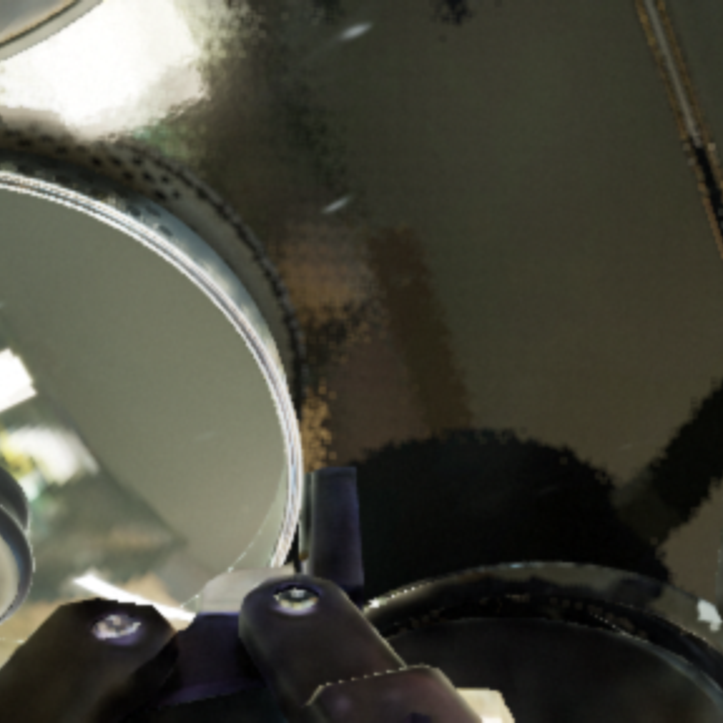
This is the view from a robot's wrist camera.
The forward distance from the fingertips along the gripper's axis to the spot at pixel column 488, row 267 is 20.8 centimetres.
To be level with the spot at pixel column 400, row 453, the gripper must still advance 22.1 centimetres.
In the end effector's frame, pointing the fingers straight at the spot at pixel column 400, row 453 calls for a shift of 0.6 centimetres to the left and 7.5 centimetres down.
